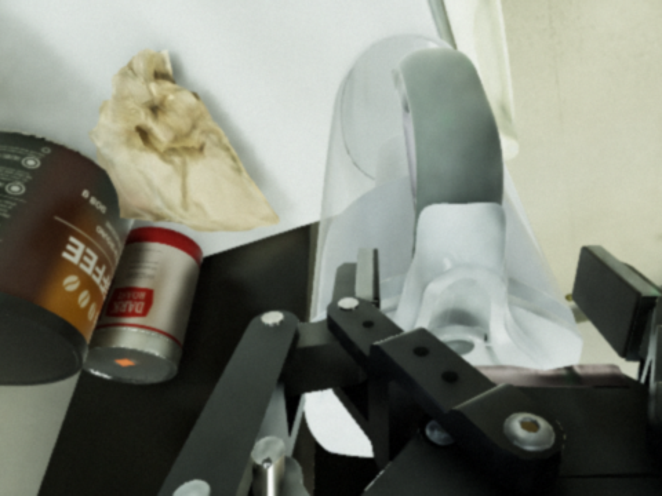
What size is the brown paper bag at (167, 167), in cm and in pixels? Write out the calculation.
Real size ≈ 14.0 cm
Opposite edges: (111, 81), (209, 232)
Size in pixels = √((209 - 111)² + (232 - 81)²) = 180 px
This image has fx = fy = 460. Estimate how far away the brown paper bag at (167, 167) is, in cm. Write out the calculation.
Distance from the camera = focal length × real size / size in pixels = 460 × 14.0 / 180 = 35.8 cm
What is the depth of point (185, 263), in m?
0.504
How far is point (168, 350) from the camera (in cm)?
44.8
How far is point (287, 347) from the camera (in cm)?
10.2
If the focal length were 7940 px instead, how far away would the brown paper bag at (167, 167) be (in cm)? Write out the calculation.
Distance from the camera = focal length × real size / size in pixels = 7940 × 14.0 / 180 = 617.6 cm
